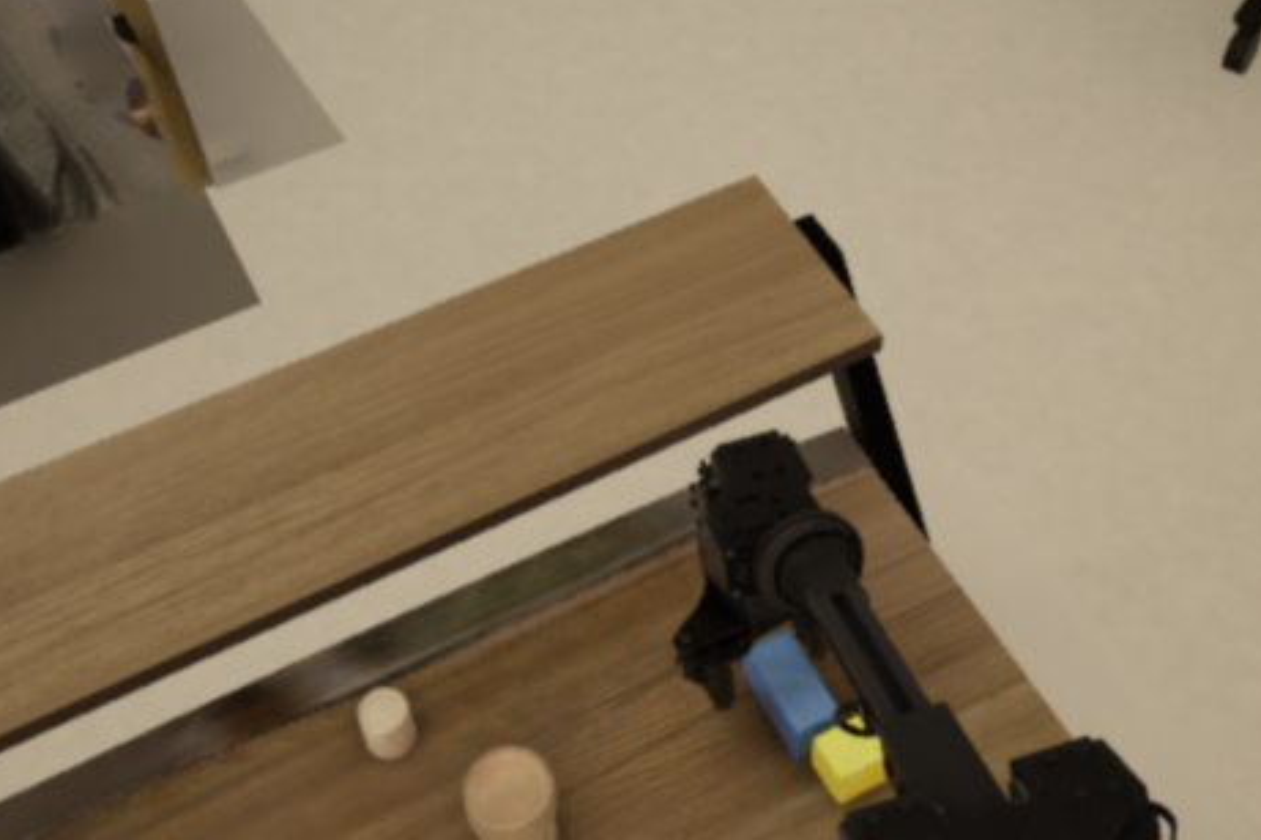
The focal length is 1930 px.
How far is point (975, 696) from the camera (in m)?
1.090
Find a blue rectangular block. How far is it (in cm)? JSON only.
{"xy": [780, 677], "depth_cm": 107.4}
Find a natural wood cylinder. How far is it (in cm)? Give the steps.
Location: (389, 715)
Endpoints: (376, 689), (398, 757)
Size in the image = √((398 − 376)² + (757 − 689)²) = 71 px
Physical size ≈ 4.1 cm
Depth = focal length × physical size ÷ size in the image = 1930 × 4.1 ÷ 71 = 111.5 cm
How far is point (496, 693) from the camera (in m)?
1.116
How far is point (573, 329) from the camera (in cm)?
112.1
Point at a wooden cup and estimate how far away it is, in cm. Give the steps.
Location: (518, 805)
Endpoints: (462, 792), (554, 792)
Size in the image = 554 − 462 = 92 px
Physical size ≈ 4.9 cm
Depth = focal length × physical size ÷ size in the image = 1930 × 4.9 ÷ 92 = 102.8 cm
